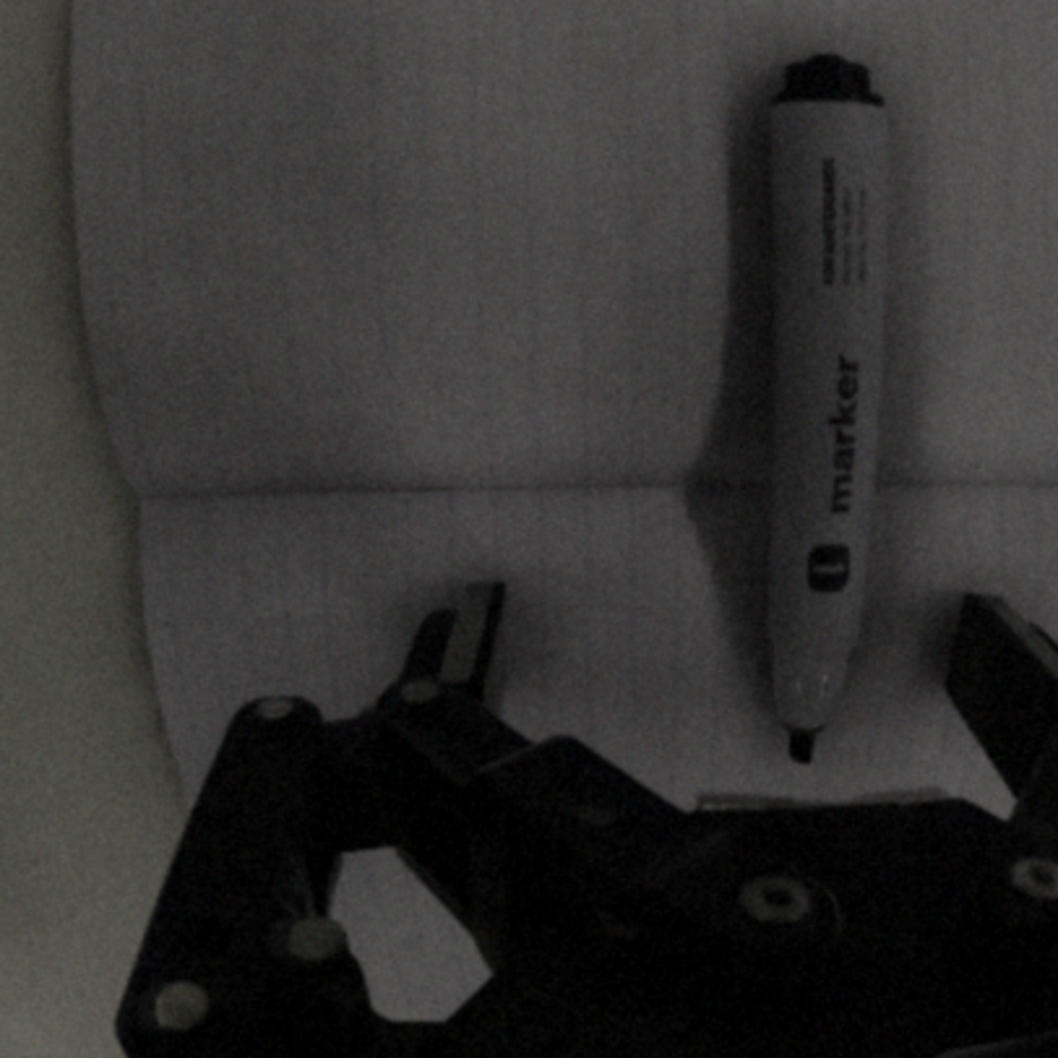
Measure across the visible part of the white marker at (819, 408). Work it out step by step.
Actual size ≈ 1.6 cm
Opposite edges: (774, 408), (877, 409)
Size in the image = √((877 − 774)² + (409 − 408)²) = 103 px
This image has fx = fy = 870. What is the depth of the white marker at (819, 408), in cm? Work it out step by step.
Depth = focal length × actual size ÷ size in the image = 870 × 1.6 ÷ 103 = 13.5 cm
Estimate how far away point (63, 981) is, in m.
0.219
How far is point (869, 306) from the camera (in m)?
0.120
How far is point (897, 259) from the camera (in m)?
0.131
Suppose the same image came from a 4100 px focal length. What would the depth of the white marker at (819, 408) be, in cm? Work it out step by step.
Depth = focal length × actual size ÷ size in the image = 4100 × 1.6 ÷ 103 = 63.7 cm
